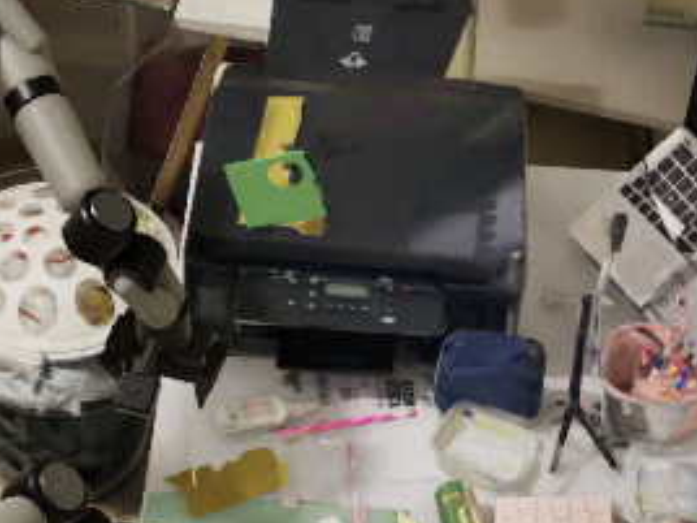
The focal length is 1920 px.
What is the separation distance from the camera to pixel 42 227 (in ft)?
9.419

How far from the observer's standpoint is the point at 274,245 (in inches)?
87.89

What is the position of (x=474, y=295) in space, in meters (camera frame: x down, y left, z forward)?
(0.040, -0.148, 2.256)

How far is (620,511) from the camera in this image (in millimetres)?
2210

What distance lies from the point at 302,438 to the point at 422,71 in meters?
0.525

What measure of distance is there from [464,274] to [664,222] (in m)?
0.341

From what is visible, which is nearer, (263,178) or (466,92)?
(263,178)

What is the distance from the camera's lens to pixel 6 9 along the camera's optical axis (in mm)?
2000

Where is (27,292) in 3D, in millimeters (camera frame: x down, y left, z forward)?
(46, 471, 2805)

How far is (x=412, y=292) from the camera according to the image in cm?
225.5

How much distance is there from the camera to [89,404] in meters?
2.836

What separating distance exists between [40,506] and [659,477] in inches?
33.28

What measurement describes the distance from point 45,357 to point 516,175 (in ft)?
2.699

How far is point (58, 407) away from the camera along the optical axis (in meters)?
2.826

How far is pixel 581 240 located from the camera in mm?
2488

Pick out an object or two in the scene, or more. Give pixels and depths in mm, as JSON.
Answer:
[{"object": "gold sheet", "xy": [243, 477], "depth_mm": 2220}, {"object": "black printer", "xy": [388, 162], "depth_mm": 2334}]

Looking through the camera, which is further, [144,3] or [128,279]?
[144,3]

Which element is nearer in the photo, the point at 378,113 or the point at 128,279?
the point at 128,279
